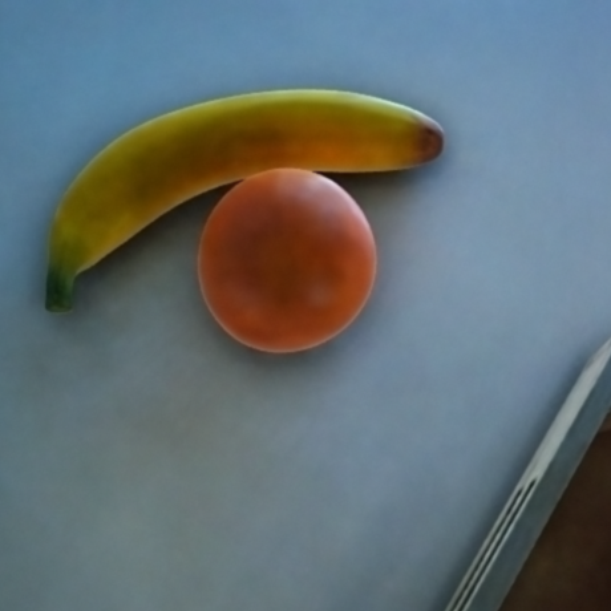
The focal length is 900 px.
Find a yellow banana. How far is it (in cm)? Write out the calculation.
Location: (203, 137)
Opposite edges: (49, 241), (387, 101)
Size in pixels = sqrt((387 - 49)**2 + (241 - 101)**2) = 366 px
Real size ~ 15.4 cm
Depth = focal length * real size / size in pixels = 900 * 15.4 / 366 = 37.9 cm
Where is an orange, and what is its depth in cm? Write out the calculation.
Location: (308, 243)
Opposite edges: (286, 169), (286, 351)
Size in pixels = 351 - 169 = 182 px
Real size ~ 7.0 cm
Depth = focal length * real size / size in pixels = 900 * 7.0 / 182 = 34.6 cm
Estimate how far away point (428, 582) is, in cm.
35.2
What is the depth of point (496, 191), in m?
0.408
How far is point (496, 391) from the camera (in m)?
0.377
